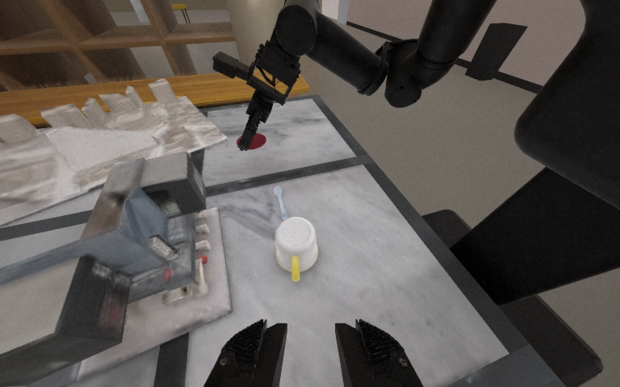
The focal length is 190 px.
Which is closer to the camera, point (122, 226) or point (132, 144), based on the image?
point (122, 226)

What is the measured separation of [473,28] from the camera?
0.962 ft

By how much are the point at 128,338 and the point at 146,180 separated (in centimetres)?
28.8

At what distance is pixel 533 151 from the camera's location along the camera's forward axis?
209 millimetres

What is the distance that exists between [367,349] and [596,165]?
0.817 feet

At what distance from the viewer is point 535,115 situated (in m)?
0.197

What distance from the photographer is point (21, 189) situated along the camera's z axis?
582 millimetres

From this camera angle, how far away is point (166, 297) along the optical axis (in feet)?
1.203

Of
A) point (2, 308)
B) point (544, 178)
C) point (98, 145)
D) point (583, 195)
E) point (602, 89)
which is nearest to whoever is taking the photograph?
point (602, 89)

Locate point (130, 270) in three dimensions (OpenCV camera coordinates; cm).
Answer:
(-29.8, 12.8, 31.9)

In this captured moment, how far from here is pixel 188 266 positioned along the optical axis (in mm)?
367

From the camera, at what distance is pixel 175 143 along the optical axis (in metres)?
0.737

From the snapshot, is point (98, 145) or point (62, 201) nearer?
point (62, 201)

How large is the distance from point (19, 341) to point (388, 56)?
72.9cm

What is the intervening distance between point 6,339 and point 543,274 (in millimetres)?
740

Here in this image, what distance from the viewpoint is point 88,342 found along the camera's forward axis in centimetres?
23.8

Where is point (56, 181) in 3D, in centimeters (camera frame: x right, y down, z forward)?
(-78.9, -3.9, 59.8)
